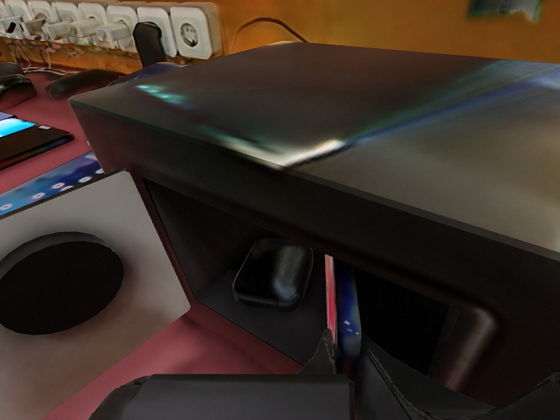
the black charger plug at (147, 43) z distance from camera:
61.1 cm
which nearer the surface at (358, 125) vs the surface at (96, 273):
the surface at (358, 125)
range to the surface at (41, 204):
13.0 cm
camera proximity the surface at (94, 203) vs the surface at (525, 180):
the surface at (525, 180)
the surface at (114, 310) z distance from camera:
16.9 cm
the surface at (182, 175) z distance from camera:
12.6 cm
